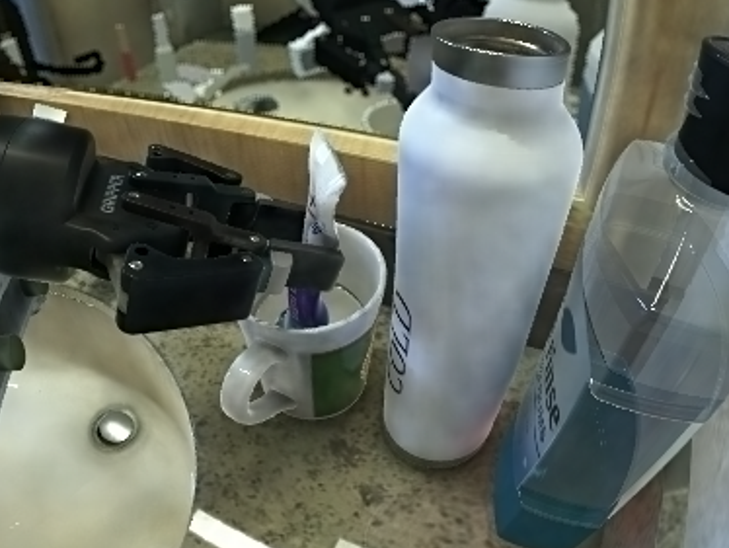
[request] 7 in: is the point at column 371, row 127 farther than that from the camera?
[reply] Yes
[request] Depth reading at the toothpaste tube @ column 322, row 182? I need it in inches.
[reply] 8.5 in
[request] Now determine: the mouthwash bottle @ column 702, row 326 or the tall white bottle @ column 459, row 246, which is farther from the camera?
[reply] The tall white bottle
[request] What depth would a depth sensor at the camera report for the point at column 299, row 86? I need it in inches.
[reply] 12.6 in
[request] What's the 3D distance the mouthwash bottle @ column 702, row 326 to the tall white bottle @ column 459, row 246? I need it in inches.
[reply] 3.5 in
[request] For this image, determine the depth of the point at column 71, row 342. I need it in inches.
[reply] 19.0 in
